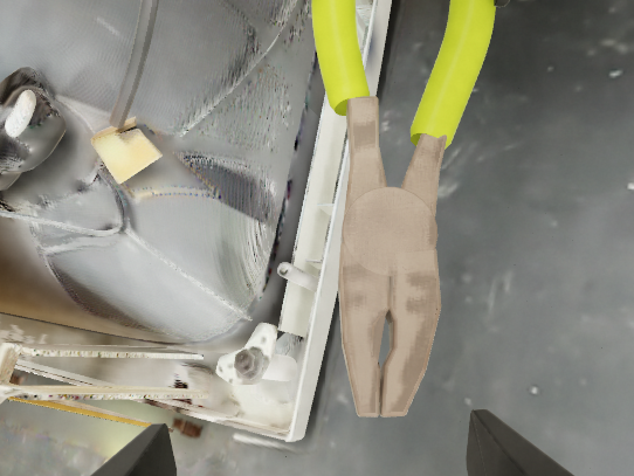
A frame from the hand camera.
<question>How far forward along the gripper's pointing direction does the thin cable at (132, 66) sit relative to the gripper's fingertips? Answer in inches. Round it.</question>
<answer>4</answer>
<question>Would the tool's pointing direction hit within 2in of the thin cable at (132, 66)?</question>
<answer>No.</answer>
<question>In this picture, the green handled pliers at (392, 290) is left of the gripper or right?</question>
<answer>right</answer>
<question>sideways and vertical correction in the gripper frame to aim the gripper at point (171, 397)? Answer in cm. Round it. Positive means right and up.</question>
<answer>-6, -8</answer>
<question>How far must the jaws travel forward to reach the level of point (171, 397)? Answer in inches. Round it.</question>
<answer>4</answer>
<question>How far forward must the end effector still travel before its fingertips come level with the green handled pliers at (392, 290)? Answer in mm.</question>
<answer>36</answer>
